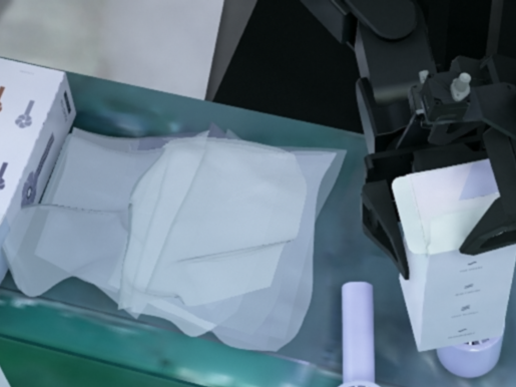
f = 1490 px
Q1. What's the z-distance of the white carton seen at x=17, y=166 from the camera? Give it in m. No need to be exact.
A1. ~1.4 m

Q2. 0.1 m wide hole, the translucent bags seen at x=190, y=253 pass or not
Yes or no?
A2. no

